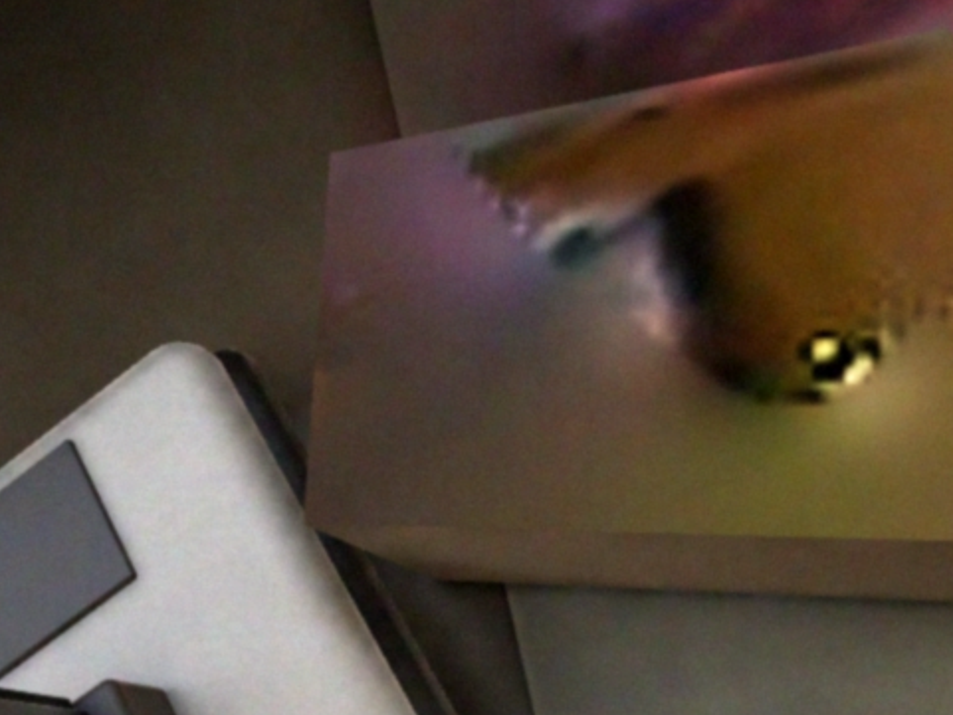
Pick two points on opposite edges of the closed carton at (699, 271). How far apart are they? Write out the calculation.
Actual size ~ 39.7 cm
Edge pixels: (686, 590), (707, 77)
Size in pixels = sqrt((707 - 686)**2 + (590 - 77)**2) = 513 px
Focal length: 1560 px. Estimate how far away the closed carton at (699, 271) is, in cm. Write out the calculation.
Depth = focal length * actual size / size in pixels = 1560 * 39.7 / 513 = 120.7 cm
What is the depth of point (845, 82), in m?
1.083
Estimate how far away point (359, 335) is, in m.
1.199
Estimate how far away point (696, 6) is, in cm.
144.8
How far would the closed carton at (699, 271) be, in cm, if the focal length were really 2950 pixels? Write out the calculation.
Depth = focal length * actual size / size in pixels = 2950 * 39.7 / 513 = 228.3 cm
